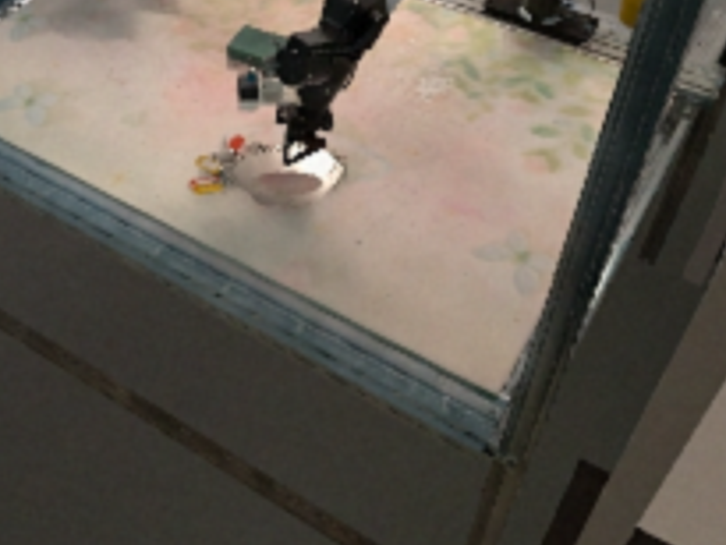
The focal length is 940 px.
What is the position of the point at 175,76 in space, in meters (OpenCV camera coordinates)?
(-0.325, -0.340, 1.572)

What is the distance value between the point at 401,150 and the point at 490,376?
0.415 metres

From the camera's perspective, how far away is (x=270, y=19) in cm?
167.9

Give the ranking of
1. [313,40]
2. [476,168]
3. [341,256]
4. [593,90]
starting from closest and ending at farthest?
[313,40], [341,256], [476,168], [593,90]

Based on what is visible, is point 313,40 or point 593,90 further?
point 593,90

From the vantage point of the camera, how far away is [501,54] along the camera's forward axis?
164.4 centimetres

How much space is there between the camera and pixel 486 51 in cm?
164.9

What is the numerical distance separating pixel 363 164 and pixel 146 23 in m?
0.528

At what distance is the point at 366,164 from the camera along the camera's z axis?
1467 millimetres

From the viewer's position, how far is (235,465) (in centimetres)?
181.9

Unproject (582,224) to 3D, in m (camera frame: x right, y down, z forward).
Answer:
(0.198, -0.046, 0.882)

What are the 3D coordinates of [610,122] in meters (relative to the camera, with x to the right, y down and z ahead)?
(0.202, -0.125, 0.782)

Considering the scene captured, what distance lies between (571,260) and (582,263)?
0.010 metres

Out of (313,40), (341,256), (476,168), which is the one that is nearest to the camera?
(313,40)

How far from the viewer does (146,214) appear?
1.383m

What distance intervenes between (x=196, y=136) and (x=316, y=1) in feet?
1.360

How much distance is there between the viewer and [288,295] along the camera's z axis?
132.1cm

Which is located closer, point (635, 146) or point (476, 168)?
point (635, 146)

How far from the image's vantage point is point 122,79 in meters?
1.560

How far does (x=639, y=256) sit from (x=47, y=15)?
149.5 centimetres

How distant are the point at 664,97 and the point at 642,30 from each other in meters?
0.061

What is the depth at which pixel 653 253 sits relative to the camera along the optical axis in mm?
2327
